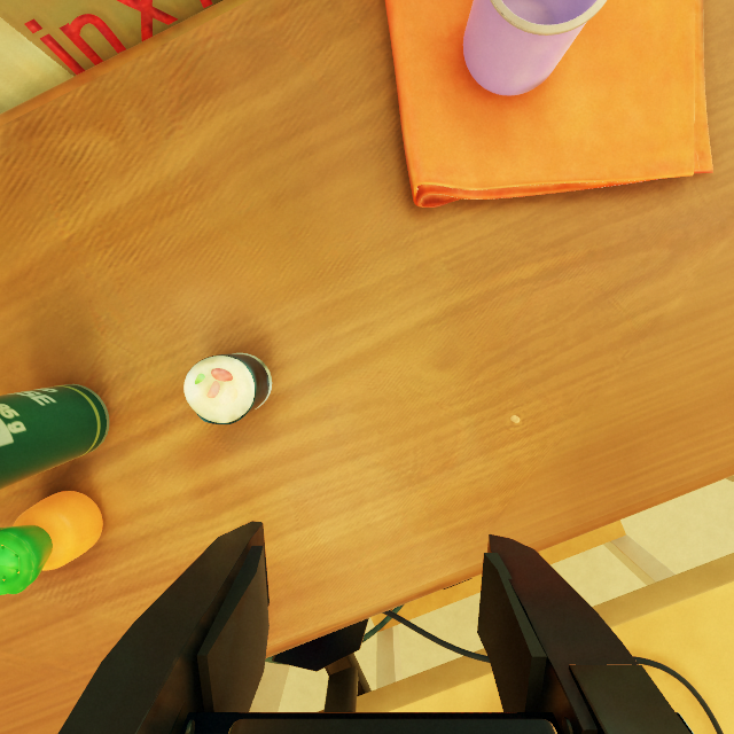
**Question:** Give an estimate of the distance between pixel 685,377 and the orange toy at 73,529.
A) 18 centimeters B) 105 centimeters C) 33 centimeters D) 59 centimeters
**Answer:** C) 33 centimeters

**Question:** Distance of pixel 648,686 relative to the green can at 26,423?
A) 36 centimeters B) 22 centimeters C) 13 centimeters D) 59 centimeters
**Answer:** B) 22 centimeters

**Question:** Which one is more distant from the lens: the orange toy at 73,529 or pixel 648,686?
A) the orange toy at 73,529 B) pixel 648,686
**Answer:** A) the orange toy at 73,529

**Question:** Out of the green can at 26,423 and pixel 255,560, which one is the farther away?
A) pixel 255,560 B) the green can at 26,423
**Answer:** B) the green can at 26,423

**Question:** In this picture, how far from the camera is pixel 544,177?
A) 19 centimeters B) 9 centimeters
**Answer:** A) 19 centimeters

